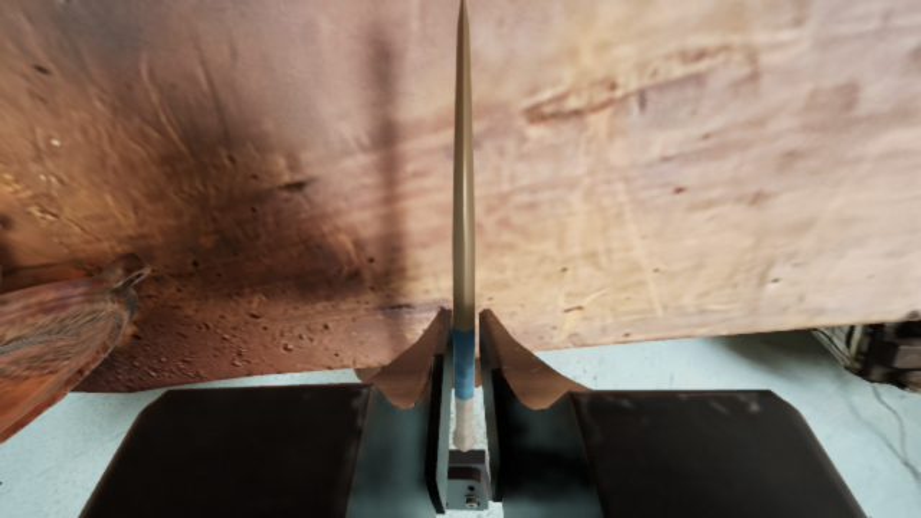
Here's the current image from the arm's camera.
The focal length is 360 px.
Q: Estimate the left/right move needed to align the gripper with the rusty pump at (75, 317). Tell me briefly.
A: Should be 0.194 metres to the left.
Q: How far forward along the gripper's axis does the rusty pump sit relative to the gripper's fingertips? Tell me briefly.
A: About 0.019 metres along the axis.
